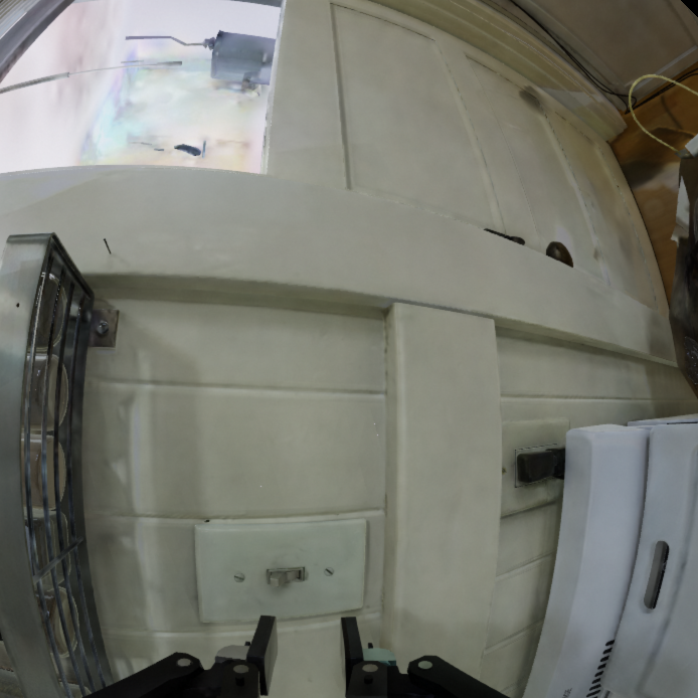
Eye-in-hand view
L/R of the spot at pixel (x=103, y=234) w.r.t. gripper: Left.
alignment offset from the gripper's centerline to the spot at pixel (x=93, y=263): Left by 135 millimetres, up by 194 millimetres.
depth at the spot at pixel (x=546, y=449): 294 millimetres.
end effector lateral offset to the spot at pixel (x=546, y=449): Right by 222 millimetres.
end effector approach offset of the spot at pixel (x=93, y=263): 19 millimetres.
